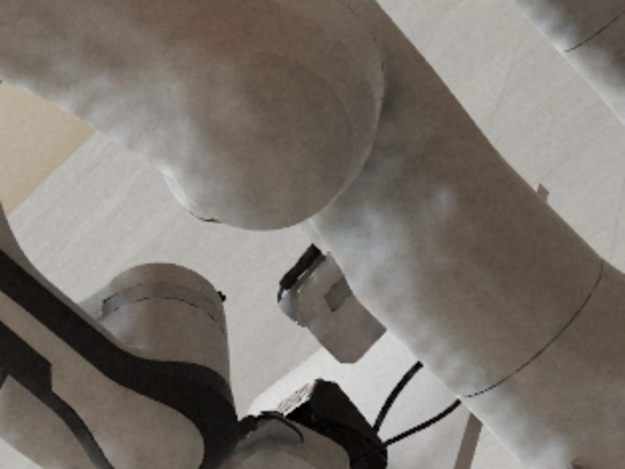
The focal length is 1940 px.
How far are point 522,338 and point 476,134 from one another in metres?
0.115

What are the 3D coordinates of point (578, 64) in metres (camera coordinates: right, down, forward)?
(0.199, -0.128, 1.530)

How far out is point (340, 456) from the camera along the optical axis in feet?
4.568

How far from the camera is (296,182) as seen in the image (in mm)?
958

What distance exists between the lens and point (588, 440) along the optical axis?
105.7 cm

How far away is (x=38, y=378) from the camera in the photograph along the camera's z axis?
122.2 centimetres

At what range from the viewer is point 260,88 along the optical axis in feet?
3.105

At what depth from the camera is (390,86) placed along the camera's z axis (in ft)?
3.532

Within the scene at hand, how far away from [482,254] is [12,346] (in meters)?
0.329

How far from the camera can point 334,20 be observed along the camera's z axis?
3.324 feet

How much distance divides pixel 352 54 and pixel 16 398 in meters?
0.439

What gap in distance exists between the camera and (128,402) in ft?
4.013

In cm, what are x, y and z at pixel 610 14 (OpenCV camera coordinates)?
(21.6, -16.1, 148.5)

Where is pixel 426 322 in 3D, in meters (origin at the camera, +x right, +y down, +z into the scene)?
(0.060, 0.047, 1.057)

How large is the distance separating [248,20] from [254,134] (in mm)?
67

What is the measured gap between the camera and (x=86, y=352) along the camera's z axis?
121.3 cm
